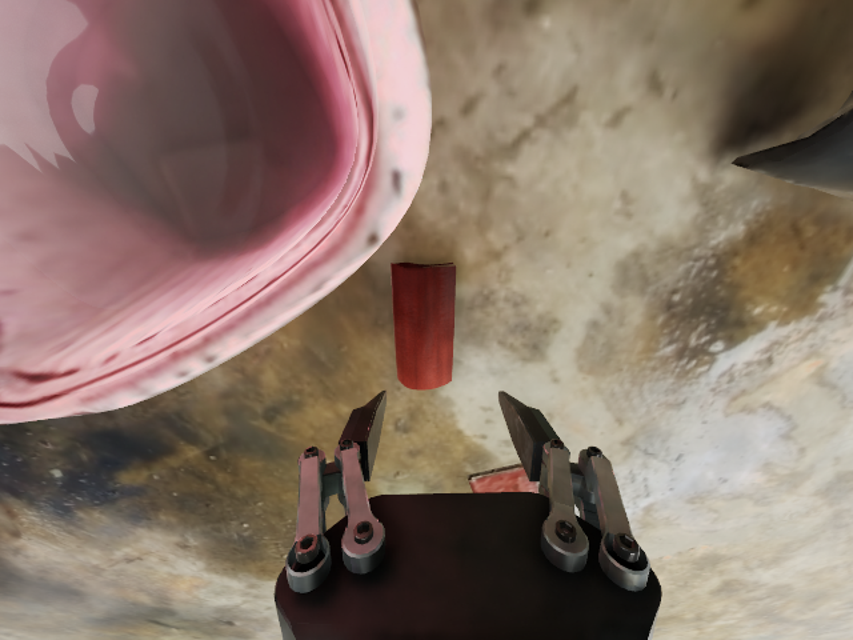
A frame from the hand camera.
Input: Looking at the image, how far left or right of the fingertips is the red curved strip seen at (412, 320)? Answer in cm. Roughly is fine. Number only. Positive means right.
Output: -2
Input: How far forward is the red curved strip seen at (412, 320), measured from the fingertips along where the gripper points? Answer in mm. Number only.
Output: 28
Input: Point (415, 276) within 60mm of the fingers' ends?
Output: No.
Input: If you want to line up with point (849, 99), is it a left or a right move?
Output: right
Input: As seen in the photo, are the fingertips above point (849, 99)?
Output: No.
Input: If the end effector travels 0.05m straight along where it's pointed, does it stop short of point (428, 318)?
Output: No.
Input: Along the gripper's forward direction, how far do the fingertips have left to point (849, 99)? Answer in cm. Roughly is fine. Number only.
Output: 2
